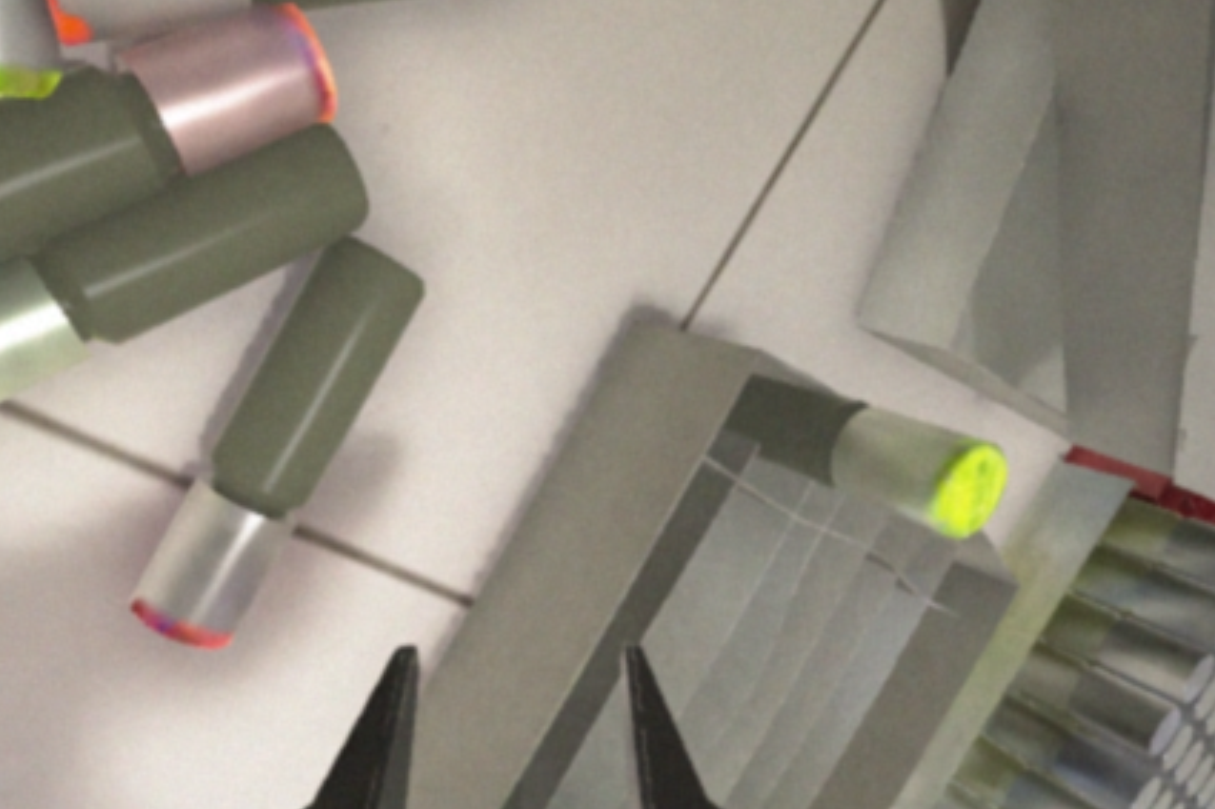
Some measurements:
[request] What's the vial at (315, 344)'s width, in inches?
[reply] About 0.7 in across.
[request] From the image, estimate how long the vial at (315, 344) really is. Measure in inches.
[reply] My estimate is 3.0 in.
